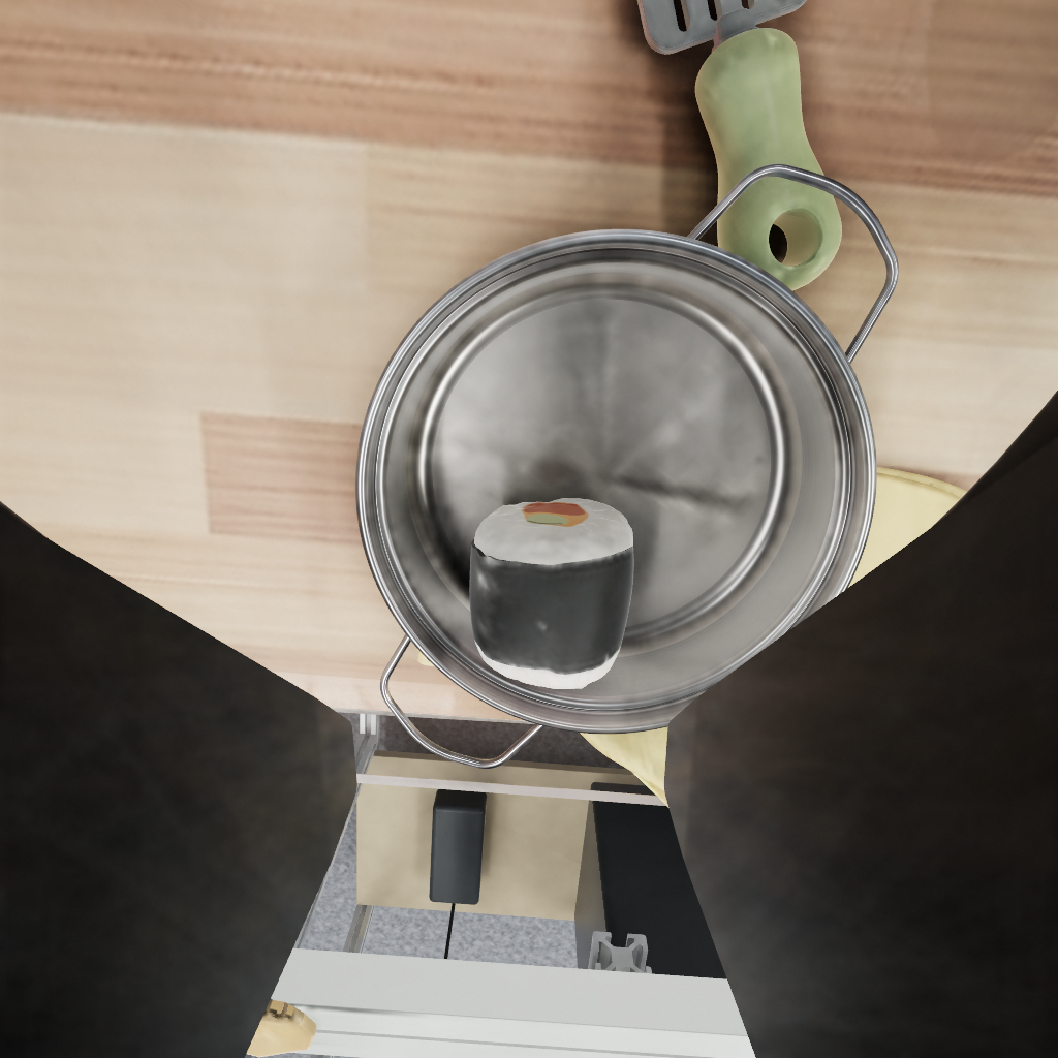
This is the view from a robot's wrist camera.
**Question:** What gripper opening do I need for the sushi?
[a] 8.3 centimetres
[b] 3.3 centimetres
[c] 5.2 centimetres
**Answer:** b

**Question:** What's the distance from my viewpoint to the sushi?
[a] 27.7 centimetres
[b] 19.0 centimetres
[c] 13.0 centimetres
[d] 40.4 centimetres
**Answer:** c

